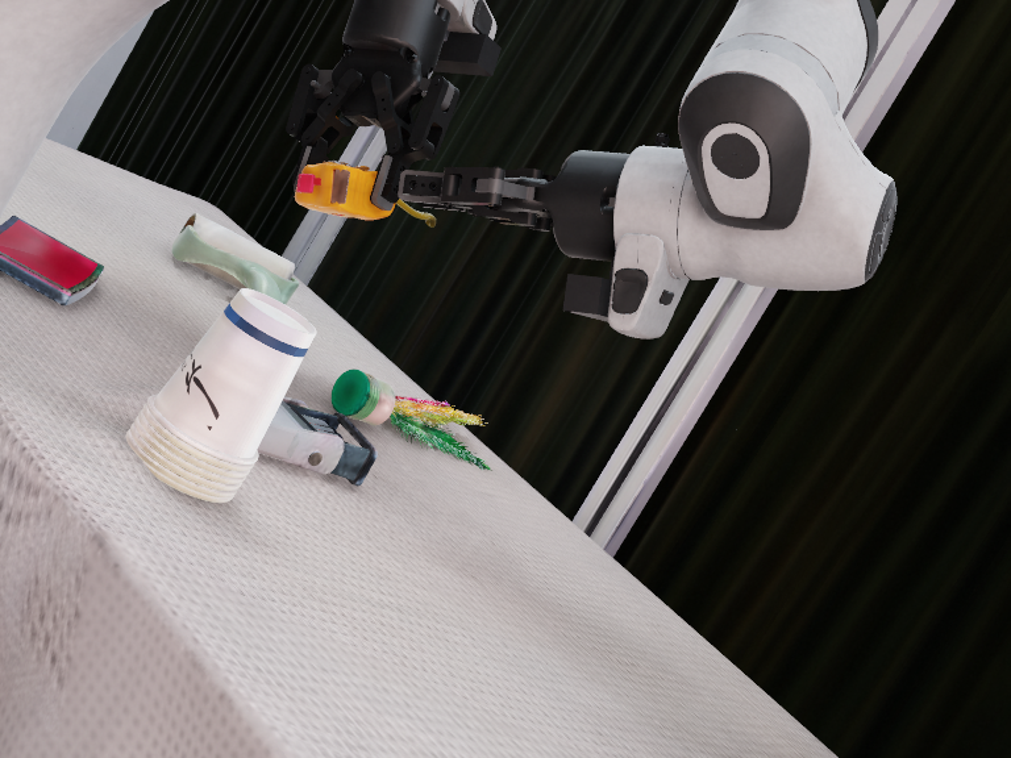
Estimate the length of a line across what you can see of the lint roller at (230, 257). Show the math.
Actual size ≈ 11.0 cm
Opposite edges: (179, 232), (295, 290)
Size in the image = sqrt((295 - 179)^2 + (290 - 232)^2) = 130 px
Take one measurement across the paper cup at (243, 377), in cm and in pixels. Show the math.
Actual size ≈ 6.1 cm
Opposite edges: (190, 351), (283, 397)
Size in the image = sqrt((283 - 190)^2 + (397 - 351)^2) = 104 px
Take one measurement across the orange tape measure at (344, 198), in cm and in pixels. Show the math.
Actual size ≈ 4.0 cm
Opposite edges: (341, 217), (350, 165)
Size in the image = sqrt((350 - 341)^2 + (217 - 165)^2) = 53 px
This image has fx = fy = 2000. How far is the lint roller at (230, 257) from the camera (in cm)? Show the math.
Distance from the camera = focal length * actual size / size in the image = 2000 * 11.0 / 130 = 169.2 cm
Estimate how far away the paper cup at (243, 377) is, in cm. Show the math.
Distance from the camera = focal length * actual size / size in the image = 2000 * 6.1 / 104 = 117.3 cm
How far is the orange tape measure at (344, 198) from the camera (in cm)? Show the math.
Distance from the camera = focal length * actual size / size in the image = 2000 * 4.0 / 53 = 150.9 cm
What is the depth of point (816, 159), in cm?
125.8
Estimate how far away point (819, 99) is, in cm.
125.2
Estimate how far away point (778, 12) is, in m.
1.286
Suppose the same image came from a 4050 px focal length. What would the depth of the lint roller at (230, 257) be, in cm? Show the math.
Distance from the camera = focal length * actual size / size in the image = 4050 * 11.0 / 130 = 342.7 cm
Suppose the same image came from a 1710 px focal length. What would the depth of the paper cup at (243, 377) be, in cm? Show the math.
Distance from the camera = focal length * actual size / size in the image = 1710 * 6.1 / 104 = 100.3 cm
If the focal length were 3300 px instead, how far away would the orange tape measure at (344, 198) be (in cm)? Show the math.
Distance from the camera = focal length * actual size / size in the image = 3300 * 4.0 / 53 = 249.1 cm
